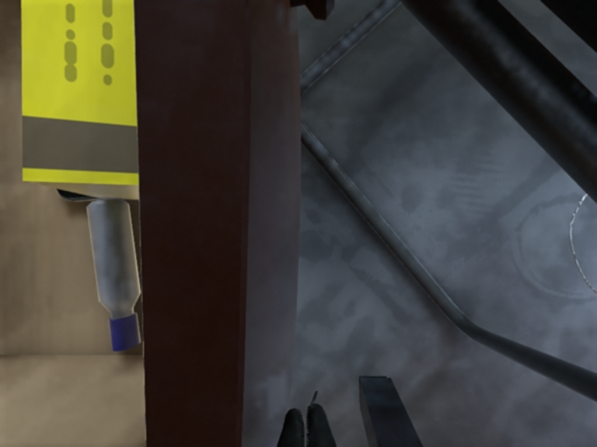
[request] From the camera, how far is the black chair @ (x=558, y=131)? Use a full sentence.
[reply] From where the picture was taken, the black chair @ (x=558, y=131) is about 11.3cm away.
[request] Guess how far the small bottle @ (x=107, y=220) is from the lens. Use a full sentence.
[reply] The distance from the camera to the small bottle @ (x=107, y=220) is 20.2cm.
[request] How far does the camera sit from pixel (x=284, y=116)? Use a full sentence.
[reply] From where the picture was taken, pixel (x=284, y=116) is about 11.3cm away.
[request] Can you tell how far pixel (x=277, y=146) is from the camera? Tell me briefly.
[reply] The image puts pixel (x=277, y=146) at a depth of 9.4cm.
